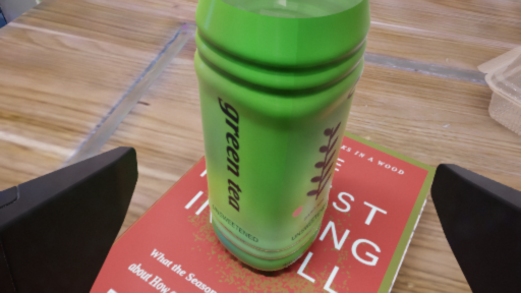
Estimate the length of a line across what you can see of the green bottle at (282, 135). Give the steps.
Actual size ~ 6.4 cm
Opposite edges: (202, 135), (343, 135)
Apparent size = 343 - 202 = 141 px
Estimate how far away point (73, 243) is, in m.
0.079
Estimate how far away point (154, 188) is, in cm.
31.8
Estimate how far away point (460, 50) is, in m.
0.503
